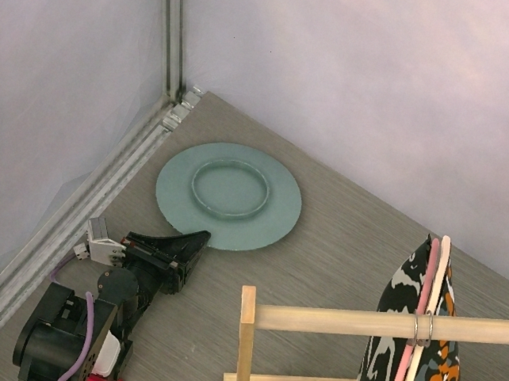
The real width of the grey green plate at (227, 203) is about 0.22 m.
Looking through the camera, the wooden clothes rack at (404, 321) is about 2.09 m away.
